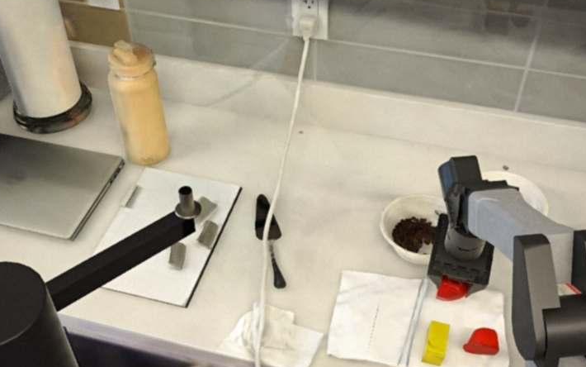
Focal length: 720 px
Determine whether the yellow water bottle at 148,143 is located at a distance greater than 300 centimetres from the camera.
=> No
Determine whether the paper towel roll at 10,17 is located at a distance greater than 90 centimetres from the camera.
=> Yes
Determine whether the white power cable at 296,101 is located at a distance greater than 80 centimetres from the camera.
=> Yes
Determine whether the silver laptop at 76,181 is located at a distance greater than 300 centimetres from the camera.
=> No
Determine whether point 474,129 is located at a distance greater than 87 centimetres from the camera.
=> Yes
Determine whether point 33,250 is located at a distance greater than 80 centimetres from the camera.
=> Yes
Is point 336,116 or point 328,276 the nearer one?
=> Point 328,276
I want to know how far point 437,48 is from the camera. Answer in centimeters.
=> 136 centimetres
